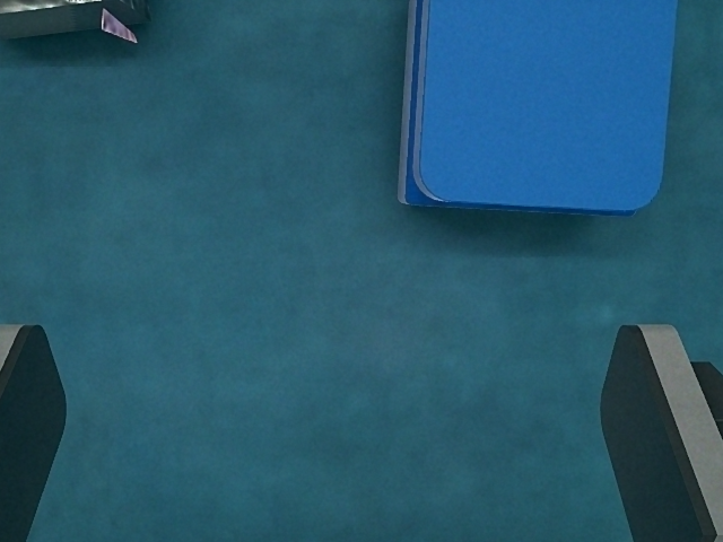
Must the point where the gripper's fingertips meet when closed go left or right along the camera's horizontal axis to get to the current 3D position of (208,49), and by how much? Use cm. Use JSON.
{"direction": "left", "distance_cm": 4.4}

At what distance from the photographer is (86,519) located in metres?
0.285

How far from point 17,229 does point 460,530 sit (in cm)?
17.7

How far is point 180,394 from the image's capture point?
282 millimetres

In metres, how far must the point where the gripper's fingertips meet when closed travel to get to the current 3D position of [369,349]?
0.146

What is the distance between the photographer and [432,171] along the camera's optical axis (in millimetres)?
216

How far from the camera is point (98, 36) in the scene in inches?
10.65

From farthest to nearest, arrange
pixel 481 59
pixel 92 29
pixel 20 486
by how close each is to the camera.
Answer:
pixel 92 29 → pixel 481 59 → pixel 20 486

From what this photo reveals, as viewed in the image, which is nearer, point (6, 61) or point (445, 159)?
point (445, 159)

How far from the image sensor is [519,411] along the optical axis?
0.284 meters

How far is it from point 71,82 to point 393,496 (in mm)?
171

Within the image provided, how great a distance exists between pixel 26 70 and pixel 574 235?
0.603 feet

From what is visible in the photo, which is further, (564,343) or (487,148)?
(564,343)

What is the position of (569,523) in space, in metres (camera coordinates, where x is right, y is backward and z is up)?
(0.070, -0.287, -0.085)

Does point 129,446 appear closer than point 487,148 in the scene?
No

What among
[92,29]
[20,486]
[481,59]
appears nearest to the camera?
[20,486]

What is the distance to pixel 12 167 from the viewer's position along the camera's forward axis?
0.274m

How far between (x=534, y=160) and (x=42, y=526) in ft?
0.659

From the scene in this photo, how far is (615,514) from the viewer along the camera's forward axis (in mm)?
287

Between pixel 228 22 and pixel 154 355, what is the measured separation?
11.0 centimetres

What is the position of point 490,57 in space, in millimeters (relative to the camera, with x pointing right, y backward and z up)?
(32, -214, 54)

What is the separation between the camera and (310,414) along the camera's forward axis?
0.283 m

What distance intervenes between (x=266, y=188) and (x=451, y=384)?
89mm

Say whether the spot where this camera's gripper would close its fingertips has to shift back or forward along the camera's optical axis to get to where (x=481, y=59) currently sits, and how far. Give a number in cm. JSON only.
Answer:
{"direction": "forward", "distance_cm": 7.8}

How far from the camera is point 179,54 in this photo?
0.271 m

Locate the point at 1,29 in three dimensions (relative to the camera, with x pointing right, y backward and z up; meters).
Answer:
(-0.108, -0.257, 0.073)

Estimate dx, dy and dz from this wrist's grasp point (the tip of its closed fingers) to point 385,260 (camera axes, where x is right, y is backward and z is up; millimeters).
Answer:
(12, -143, 14)
